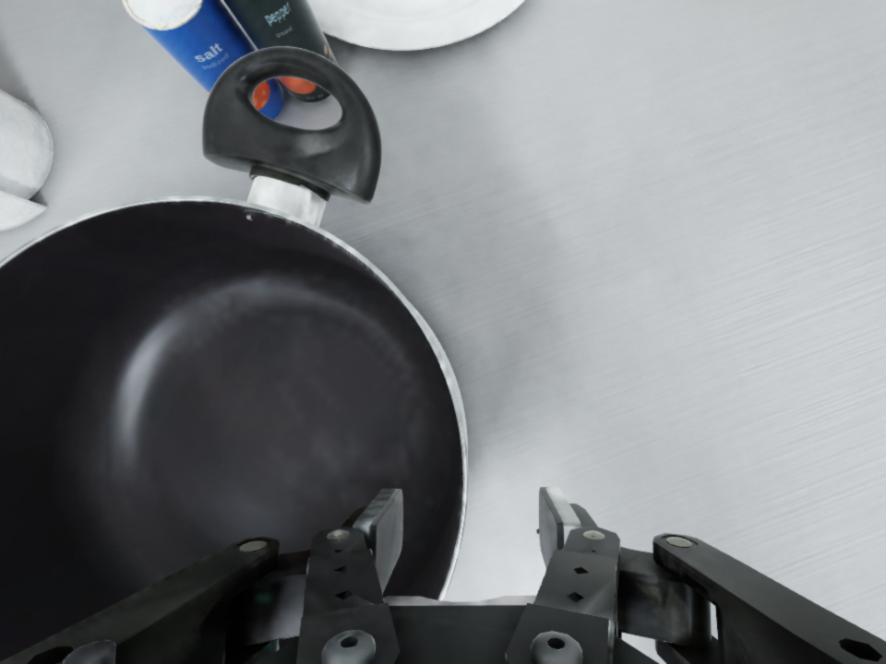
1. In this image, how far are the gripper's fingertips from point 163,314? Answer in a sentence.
The separation between the fingertips and point 163,314 measures 24.2 cm.
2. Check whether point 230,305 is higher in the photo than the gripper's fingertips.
Yes.
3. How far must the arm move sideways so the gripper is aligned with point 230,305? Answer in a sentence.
The lateral move that lines the hand up with point 230,305 is 16.1 cm left.
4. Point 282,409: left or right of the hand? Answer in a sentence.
To line up with point 282,409, the gripper must shift left.
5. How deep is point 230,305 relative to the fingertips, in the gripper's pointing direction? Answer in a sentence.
The remaining forward travel before the fingers are even with point 230,305 is 12.4 cm.
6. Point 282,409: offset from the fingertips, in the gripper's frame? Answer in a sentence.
Measured from the fingertips in gripper coordinates, point 282,409 lies 12.6 cm left, 2.1 cm up and 12.7 cm forward.
